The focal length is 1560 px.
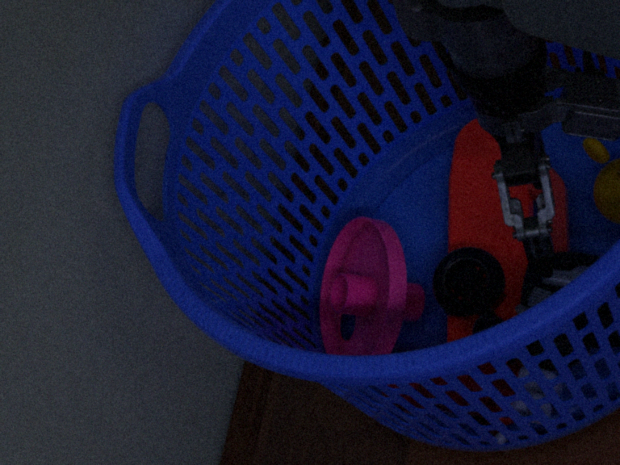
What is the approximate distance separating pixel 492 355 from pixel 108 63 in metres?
0.462

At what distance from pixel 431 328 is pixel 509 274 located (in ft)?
0.289

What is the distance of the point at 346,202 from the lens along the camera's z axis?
4.918 ft

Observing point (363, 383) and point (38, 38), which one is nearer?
point (363, 383)

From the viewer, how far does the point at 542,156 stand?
1.124 metres

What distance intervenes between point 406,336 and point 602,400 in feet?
0.721

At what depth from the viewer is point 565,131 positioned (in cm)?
111.5

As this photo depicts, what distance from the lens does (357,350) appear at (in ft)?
4.567

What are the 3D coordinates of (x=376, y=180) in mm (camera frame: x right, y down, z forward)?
(64, -50, 1513)

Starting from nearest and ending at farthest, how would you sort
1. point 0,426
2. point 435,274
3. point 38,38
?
point 0,426
point 38,38
point 435,274

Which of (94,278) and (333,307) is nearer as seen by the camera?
(94,278)

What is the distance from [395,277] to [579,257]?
0.156 m

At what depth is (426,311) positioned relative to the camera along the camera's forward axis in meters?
1.410

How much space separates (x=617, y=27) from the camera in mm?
847

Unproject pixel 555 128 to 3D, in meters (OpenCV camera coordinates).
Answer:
(0.230, -0.097, 1.463)

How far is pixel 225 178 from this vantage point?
58.51 inches

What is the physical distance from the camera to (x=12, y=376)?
46.98 inches

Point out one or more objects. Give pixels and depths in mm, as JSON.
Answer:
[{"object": "black toy motorcycle", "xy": [492, 295], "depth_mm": 1332}, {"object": "blue basket", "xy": [402, 169], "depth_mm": 1514}]
